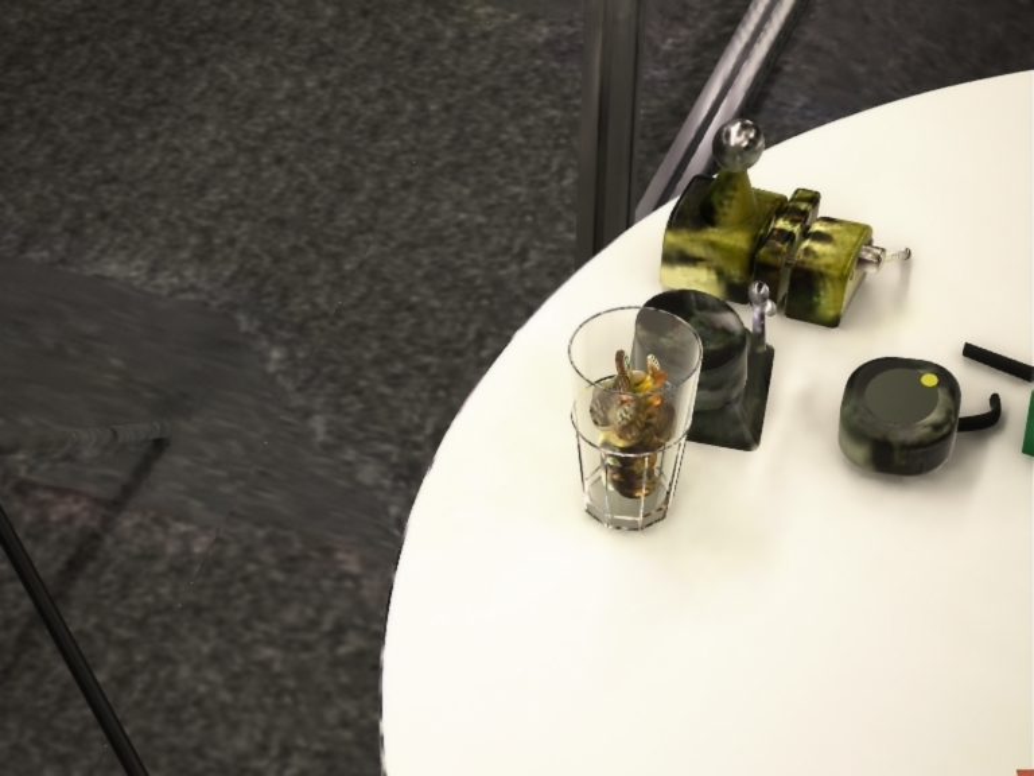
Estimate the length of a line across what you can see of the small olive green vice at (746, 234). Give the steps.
Actual size ≈ 13.0 cm
Edge pixels: (686, 186), (844, 314)
Apparent size = √((844 - 686)² + (314 - 186)²) = 203 px
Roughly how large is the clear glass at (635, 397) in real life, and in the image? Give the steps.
Actual size ≈ 13.3 cm
Edge pixels: (635, 306), (635, 530)
Apparent size = 530 - 306 = 224 px
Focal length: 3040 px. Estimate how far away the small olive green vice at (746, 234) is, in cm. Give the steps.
Depth = focal length × actual size / apparent size = 3040 × 13.0 / 203 = 194.7 cm
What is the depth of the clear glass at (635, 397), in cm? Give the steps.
Depth = focal length × actual size / apparent size = 3040 × 13.3 / 224 = 180.5 cm
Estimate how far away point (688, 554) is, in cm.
177.5
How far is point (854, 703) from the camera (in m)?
1.69
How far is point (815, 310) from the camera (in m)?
1.92
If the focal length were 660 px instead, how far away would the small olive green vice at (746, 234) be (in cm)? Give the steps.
Depth = focal length × actual size / apparent size = 660 × 13.0 / 203 = 42.3 cm
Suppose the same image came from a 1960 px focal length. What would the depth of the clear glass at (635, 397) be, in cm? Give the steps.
Depth = focal length × actual size / apparent size = 1960 × 13.3 / 224 = 116.4 cm
